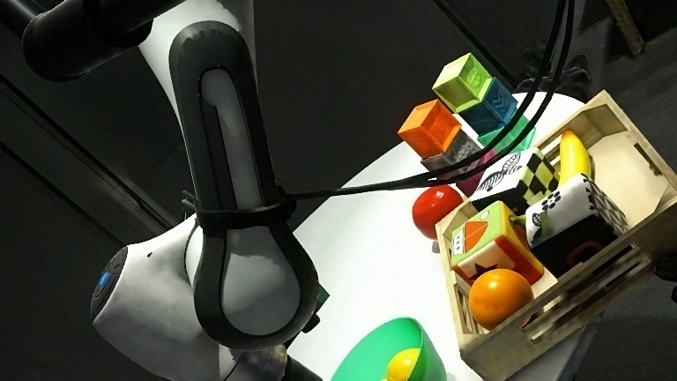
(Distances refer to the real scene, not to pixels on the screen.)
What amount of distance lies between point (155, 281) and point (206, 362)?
85 millimetres

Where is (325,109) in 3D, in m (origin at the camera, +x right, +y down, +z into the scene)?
(-0.035, -0.219, 2.305)

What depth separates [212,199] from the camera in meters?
0.640

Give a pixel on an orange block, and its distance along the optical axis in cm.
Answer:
(427, 134), 114.7 cm

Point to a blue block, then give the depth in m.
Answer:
(488, 119), 1.220 m

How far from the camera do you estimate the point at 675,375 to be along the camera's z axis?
1751 mm

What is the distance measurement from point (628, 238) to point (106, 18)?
2.293 feet

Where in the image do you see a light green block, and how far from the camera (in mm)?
(462, 76), 1191 mm

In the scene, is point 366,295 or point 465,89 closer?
point 465,89

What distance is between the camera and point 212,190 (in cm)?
63.9

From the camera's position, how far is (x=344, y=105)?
7.772 feet

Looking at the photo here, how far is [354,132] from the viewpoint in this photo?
235.1 centimetres

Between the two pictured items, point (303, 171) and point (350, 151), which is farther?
point (350, 151)

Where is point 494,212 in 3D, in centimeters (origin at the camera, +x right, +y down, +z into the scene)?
(18.3, 2.6, 98.9)

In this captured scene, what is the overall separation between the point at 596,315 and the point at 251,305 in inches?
15.45

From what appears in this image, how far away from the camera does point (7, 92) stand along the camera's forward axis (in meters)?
1.686

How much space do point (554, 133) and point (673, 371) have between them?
2.994 ft

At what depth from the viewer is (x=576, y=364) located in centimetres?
85.0

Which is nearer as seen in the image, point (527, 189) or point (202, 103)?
point (202, 103)

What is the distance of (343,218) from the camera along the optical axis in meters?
1.599
